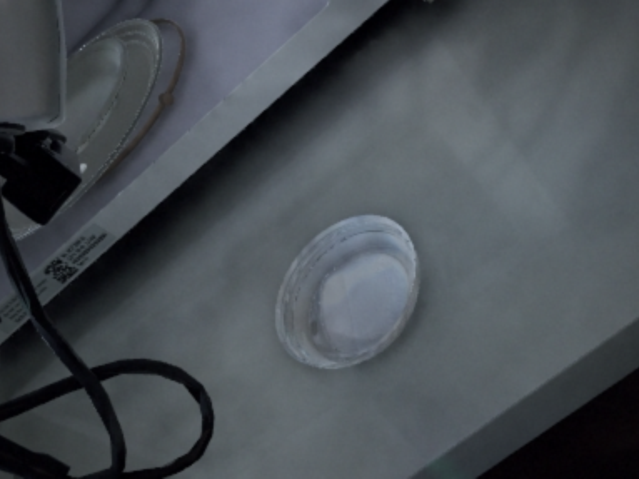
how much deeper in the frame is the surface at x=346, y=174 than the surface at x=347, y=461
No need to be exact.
12 cm
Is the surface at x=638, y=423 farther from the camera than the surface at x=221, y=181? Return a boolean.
false
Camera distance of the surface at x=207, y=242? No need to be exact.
53 cm
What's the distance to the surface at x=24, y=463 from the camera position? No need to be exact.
29 cm
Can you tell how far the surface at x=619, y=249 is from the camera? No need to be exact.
32 cm
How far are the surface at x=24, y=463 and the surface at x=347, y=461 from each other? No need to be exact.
15 cm
